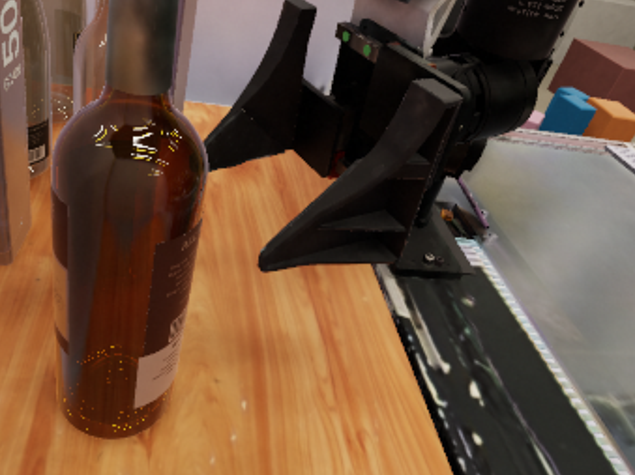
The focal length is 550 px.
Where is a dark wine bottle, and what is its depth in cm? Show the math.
Location: (156, 154)
Edges: (51, 170), (207, 170)
Size in the image = 207 - 51 = 156 px
Real size ≈ 7.1 cm
Depth = focal length * real size / size in the image = 550 * 7.1 / 156 = 25.0 cm
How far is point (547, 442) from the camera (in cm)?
39.9
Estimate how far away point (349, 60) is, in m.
0.340
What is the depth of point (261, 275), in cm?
49.3
